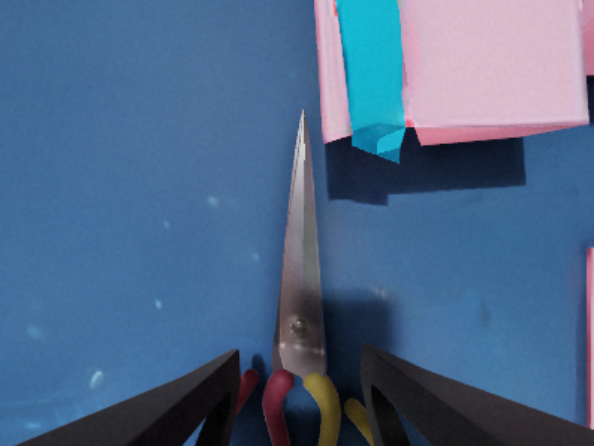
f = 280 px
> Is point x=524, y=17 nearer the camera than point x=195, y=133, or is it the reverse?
point x=524, y=17
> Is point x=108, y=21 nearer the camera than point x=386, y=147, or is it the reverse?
point x=386, y=147
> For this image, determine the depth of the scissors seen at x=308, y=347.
11.5cm
